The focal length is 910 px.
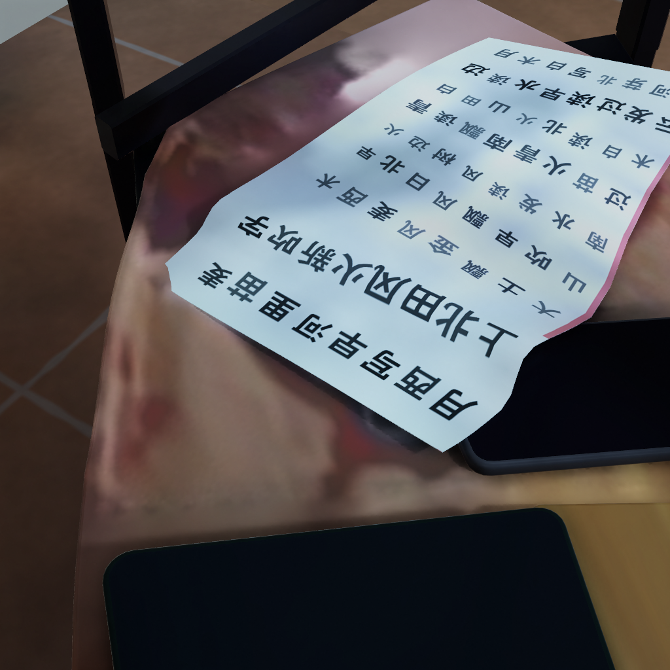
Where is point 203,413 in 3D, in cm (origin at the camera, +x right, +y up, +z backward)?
(-5.7, -3.4, -39.1)

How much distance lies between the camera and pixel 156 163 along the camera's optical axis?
0.512 m

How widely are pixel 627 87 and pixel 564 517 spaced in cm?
32.9

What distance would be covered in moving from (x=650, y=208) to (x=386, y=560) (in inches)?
10.62

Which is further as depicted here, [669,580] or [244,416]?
[244,416]

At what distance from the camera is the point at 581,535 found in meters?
0.333

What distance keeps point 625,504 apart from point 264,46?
0.362m

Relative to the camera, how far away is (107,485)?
368mm

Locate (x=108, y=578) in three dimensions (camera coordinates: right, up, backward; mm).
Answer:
(-78, -83, -311)

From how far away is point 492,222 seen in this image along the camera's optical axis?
0.466 m

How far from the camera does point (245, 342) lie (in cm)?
41.8

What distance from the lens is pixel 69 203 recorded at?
1.208 meters

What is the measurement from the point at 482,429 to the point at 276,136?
238mm

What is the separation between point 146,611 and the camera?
11.92 inches

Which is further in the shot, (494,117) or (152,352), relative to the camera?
(494,117)

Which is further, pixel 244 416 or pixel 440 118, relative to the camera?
pixel 440 118

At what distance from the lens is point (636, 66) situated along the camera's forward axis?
0.578m
